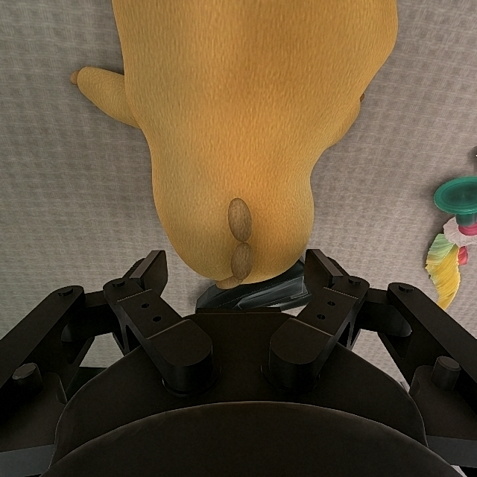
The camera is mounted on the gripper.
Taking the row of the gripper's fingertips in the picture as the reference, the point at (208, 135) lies above it.
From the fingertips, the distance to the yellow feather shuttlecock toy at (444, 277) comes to 224 millimeters.
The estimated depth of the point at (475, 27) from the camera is 147 millimeters.
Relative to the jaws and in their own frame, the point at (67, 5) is 95 millimeters left, 143 millimeters up and 33 millimeters forward.
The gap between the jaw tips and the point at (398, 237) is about 163 millimeters.
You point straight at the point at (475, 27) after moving 146 millimeters right and 136 millimeters up.
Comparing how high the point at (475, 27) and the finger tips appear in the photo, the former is higher.
